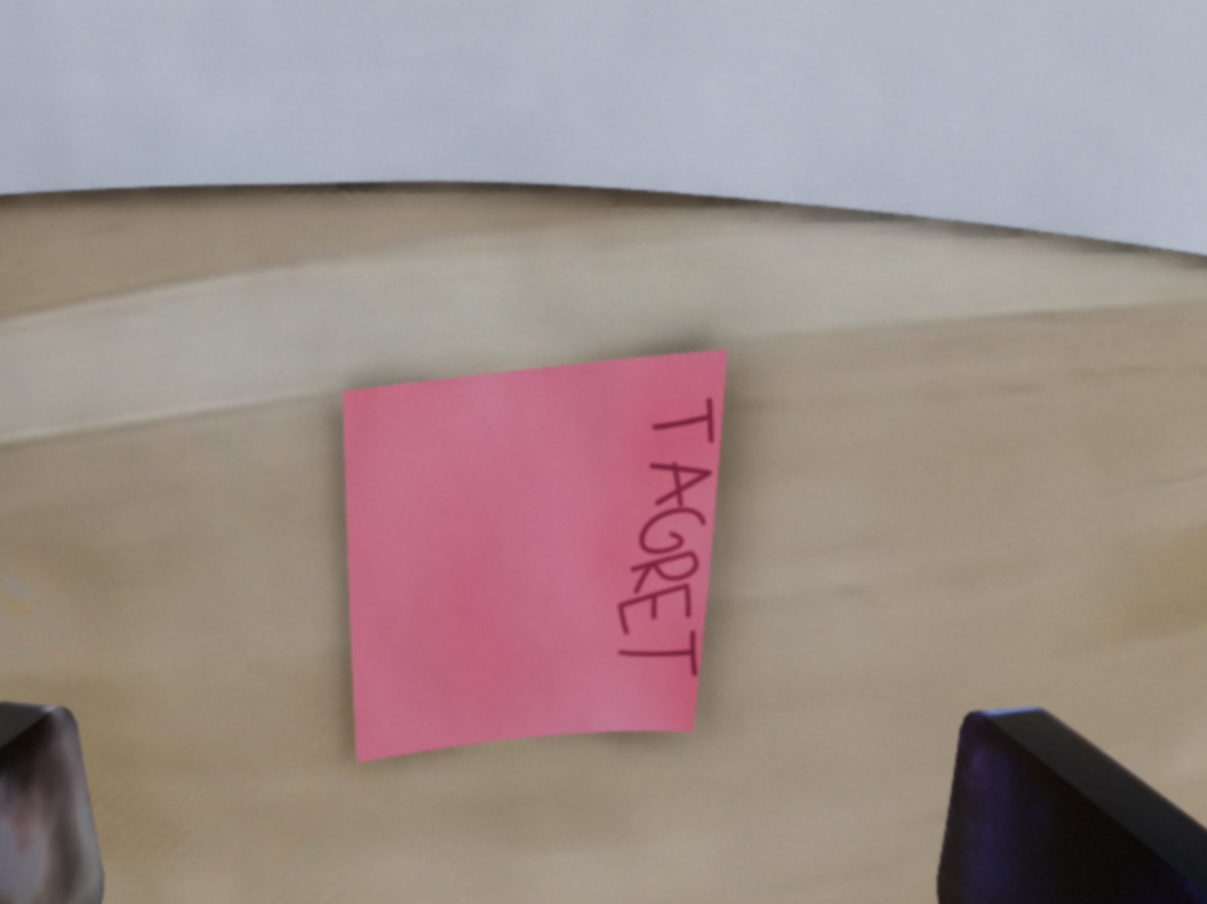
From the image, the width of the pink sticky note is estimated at 71 millimeters.
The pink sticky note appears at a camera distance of 191 millimeters.
